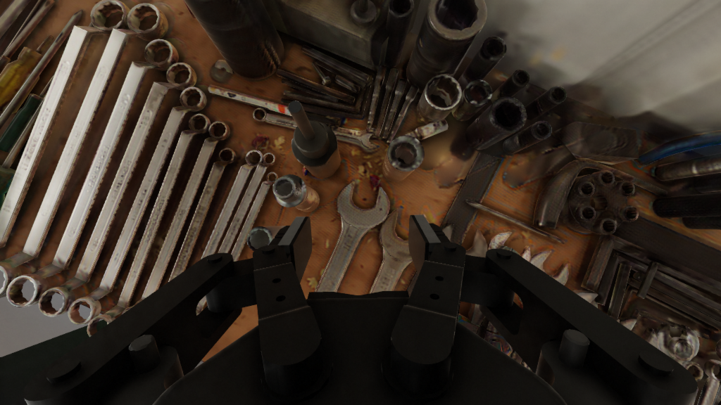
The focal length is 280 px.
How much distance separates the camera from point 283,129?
0.952 feet

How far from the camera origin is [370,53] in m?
0.270

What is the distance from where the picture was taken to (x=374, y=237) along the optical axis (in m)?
0.282

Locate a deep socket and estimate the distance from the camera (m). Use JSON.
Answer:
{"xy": [404, 162], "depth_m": 0.275}

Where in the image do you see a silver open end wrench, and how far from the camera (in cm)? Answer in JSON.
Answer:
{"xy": [350, 234], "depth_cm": 27.5}

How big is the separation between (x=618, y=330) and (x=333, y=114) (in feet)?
0.895

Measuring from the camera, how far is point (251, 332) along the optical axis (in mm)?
70

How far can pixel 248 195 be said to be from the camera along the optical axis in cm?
27.3

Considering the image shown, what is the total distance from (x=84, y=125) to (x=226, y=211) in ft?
0.531

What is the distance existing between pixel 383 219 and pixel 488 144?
126 mm

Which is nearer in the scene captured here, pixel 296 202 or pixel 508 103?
pixel 296 202

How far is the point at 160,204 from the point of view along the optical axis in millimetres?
269

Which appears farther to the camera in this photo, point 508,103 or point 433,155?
point 433,155

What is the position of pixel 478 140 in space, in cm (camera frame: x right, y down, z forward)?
(11.6, -6.1, 27.1)

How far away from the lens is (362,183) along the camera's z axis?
286 mm

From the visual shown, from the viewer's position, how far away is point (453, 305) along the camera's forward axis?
69 millimetres

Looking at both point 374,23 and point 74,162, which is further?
point 74,162

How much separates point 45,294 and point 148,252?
0.090 metres

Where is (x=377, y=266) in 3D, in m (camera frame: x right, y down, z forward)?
(0.017, 0.065, 0.279)
